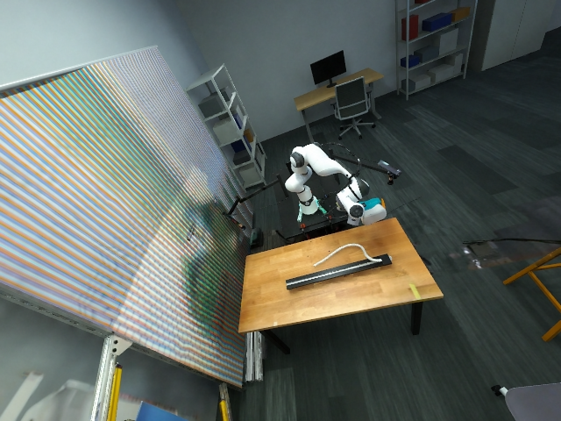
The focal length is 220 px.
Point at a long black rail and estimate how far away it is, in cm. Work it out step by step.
Pixel: (328, 274)
Edges: (286, 286), (391, 258)
Span in the image = sqrt((391 - 286)^2 + (286 - 258)^2) = 109 px
True span ≈ 67.6 cm
Distance from the camera = focal length * true span / span in the image = 220 * 67.6 / 109 = 136.4 cm
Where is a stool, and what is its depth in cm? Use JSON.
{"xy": [555, 254], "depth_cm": 133.1}
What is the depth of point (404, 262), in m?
1.357
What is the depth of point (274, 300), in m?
1.488
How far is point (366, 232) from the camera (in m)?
1.606
